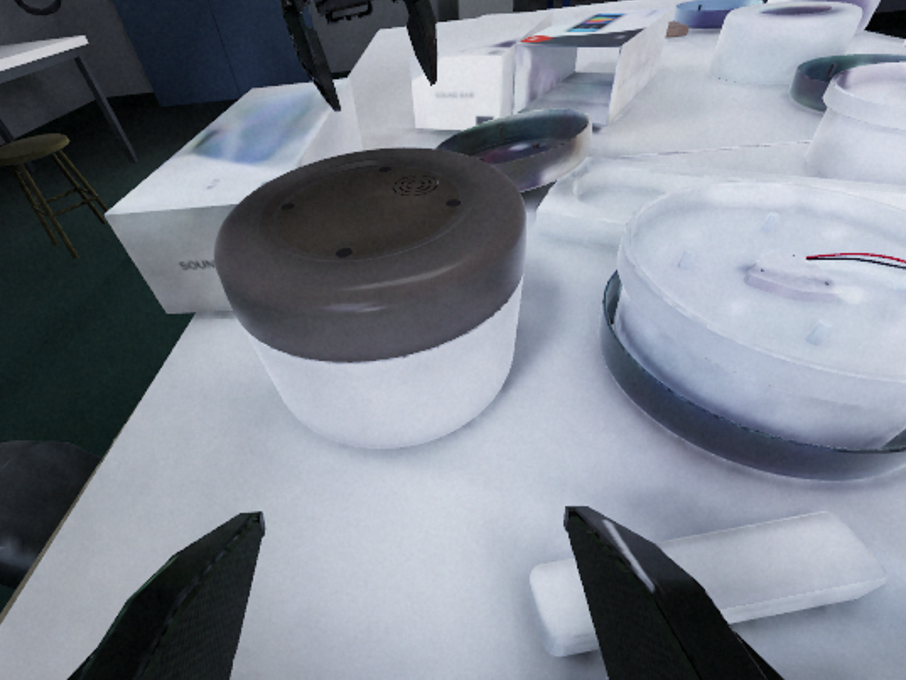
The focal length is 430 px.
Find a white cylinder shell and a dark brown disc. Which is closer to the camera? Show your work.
White cylinder shell: pixel (473, 375), depth ~ 22.8 cm
Dark brown disc: pixel (351, 259), depth ~ 19.9 cm
Depths: 19.9 < 22.8
Closer: dark brown disc
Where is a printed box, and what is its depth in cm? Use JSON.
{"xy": [554, 49], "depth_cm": 71.3}
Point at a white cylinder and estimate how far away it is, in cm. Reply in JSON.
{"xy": [765, 31], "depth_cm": 63.0}
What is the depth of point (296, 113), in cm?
46.0
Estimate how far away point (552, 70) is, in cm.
73.3
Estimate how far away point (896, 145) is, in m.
0.380
